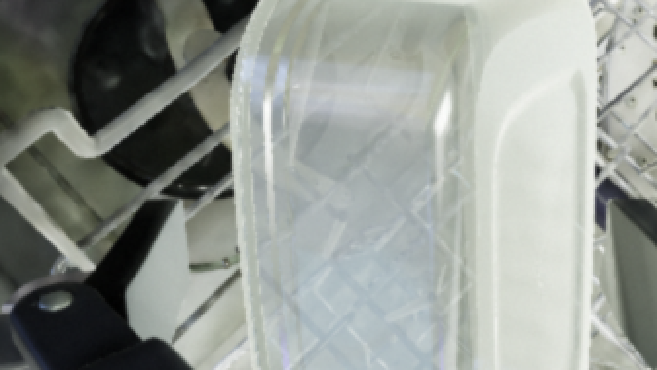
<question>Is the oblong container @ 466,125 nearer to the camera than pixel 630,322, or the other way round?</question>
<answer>pixel 630,322</answer>
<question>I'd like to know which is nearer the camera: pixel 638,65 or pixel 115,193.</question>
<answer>pixel 638,65</answer>
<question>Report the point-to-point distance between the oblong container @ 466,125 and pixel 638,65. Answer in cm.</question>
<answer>33.2 centimeters</answer>
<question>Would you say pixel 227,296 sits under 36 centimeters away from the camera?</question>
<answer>no</answer>
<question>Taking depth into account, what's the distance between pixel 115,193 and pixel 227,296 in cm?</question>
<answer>15.8 centimeters</answer>
